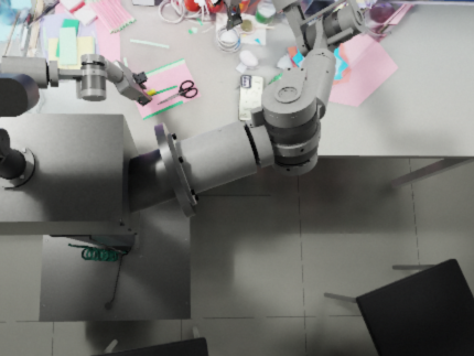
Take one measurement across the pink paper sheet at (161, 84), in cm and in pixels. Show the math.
Physical span ≈ 14.5 cm
Edges: (155, 69), (171, 107)
Apparent span = √((171 - 155)² + (107 - 69)²) = 41 px
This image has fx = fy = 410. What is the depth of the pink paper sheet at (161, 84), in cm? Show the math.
Distance = focal length · physical span / apparent span = 410 · 14.5 / 41 = 145.0 cm
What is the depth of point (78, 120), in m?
0.619
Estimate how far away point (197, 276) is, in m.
2.021
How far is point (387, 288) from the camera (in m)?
1.602
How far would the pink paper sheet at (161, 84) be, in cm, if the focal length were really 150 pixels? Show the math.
Distance = focal length · physical span / apparent span = 150 · 14.5 / 41 = 53.0 cm
